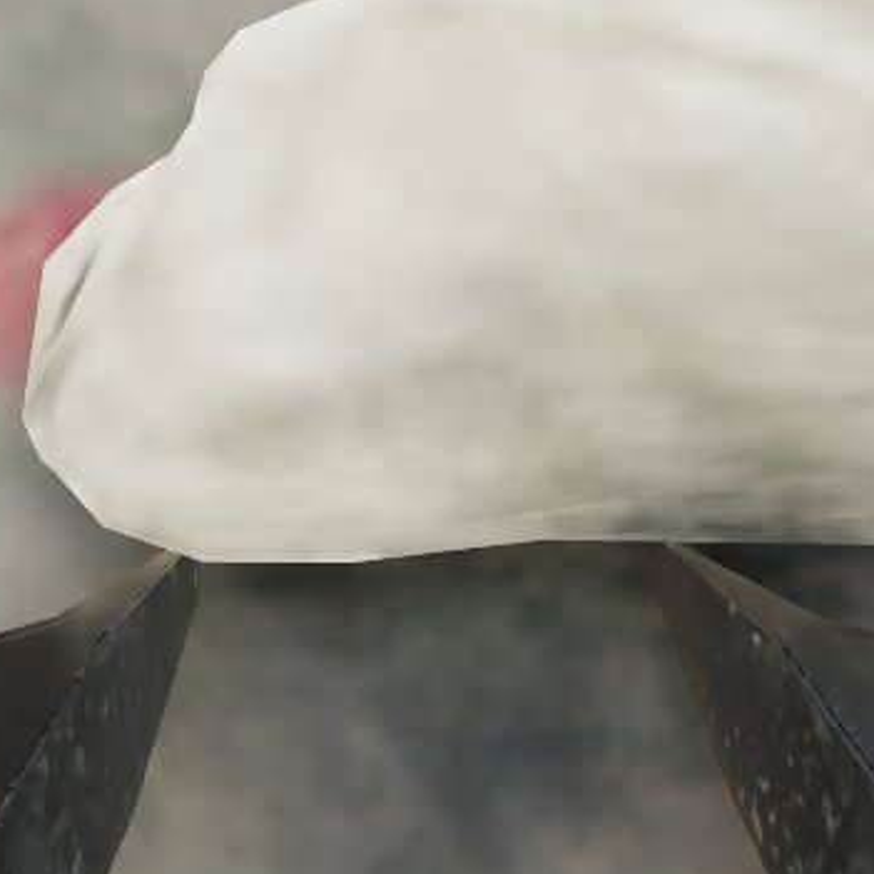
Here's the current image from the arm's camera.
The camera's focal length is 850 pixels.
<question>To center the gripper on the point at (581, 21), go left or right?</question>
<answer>To center on the point at (581, 21), the arm must translate right.</answer>
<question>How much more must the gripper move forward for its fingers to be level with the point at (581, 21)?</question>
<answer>Depth-wise, along the approach, the point at (581, 21) lies in front of the fingers by 0.3 in.</answer>
